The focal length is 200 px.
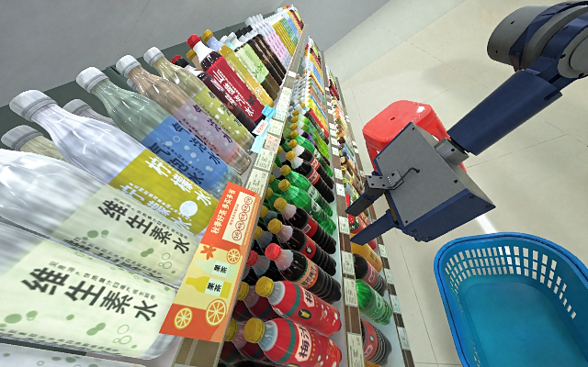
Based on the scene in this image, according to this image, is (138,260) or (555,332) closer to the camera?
(138,260)

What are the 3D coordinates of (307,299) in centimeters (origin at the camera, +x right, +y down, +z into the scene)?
(2.5, 21.7, 37.5)

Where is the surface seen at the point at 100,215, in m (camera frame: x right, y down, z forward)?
(-0.179, 0.029, 0.186)

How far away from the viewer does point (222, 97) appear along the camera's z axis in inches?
16.98

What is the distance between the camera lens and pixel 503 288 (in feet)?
2.33

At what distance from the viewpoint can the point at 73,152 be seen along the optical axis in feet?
0.67

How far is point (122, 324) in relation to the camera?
17.2 cm

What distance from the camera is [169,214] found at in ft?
0.85

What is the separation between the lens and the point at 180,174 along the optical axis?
27.3cm

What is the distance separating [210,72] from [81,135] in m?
0.33

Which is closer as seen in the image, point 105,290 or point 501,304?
point 105,290

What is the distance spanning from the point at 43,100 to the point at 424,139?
428 millimetres

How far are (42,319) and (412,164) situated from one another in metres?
0.38

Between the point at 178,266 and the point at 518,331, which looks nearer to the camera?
the point at 178,266

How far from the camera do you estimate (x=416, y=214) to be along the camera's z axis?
238 millimetres

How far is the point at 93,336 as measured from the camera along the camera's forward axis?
0.16m

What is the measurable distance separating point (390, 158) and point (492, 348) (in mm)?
817
